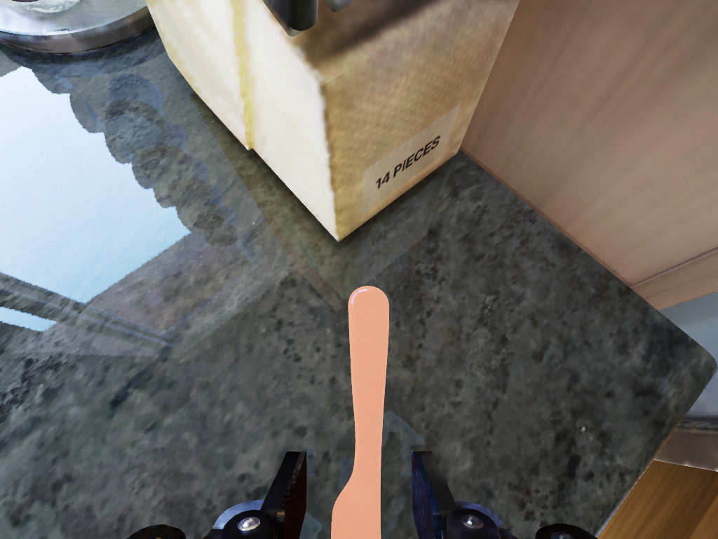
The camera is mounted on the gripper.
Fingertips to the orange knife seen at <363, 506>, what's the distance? Around 0.045 meters
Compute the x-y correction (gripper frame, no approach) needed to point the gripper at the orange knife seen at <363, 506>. 0.002 meters to the right, 0.030 meters down
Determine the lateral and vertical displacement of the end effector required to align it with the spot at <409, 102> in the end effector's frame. 0.020 meters to the right, 0.145 meters up
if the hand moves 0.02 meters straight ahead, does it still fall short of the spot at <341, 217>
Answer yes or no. Yes
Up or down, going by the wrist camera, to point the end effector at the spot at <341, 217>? Up
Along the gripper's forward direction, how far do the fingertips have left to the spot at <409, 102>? Around 0.008 meters
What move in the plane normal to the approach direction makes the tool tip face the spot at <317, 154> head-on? 0.017 meters to the left, 0.122 meters up
